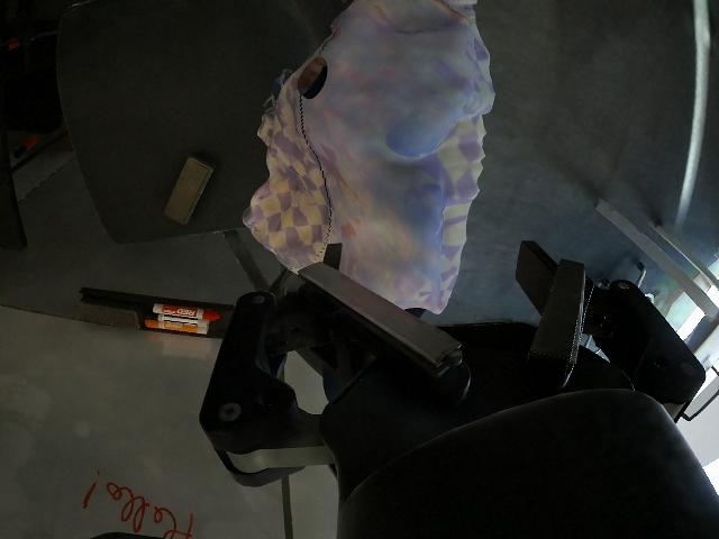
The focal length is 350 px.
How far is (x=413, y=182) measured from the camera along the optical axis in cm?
17.6

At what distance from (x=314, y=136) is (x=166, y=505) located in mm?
491

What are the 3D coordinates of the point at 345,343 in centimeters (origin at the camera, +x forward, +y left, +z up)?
(9.9, 0.4, -2.1)

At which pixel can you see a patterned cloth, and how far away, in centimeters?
(372, 131), 15.4 centimeters

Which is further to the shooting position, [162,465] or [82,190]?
[82,190]

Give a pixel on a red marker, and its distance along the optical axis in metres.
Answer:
(196, 312), 0.563 metres

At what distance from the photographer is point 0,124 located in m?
0.325

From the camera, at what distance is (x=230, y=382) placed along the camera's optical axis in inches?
3.13

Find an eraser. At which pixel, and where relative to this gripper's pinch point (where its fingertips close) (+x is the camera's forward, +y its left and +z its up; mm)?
(197,173), offset (363, 313, 153)

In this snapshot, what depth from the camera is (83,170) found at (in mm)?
518

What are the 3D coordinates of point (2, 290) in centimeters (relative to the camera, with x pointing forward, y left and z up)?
(49.8, 81.5, -4.7)

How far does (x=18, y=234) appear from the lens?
0.450 m

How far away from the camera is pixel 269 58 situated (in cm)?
48.0

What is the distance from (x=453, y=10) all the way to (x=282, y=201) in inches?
7.26

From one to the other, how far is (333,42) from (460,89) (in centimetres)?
6.8

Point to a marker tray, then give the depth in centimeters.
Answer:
(219, 328), 61.7 centimeters

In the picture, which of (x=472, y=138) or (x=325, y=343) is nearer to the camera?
(x=325, y=343)

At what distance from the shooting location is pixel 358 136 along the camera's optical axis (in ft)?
0.527

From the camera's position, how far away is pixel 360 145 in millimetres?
167

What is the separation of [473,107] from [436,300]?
13.0 centimetres

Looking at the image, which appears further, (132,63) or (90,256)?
(90,256)
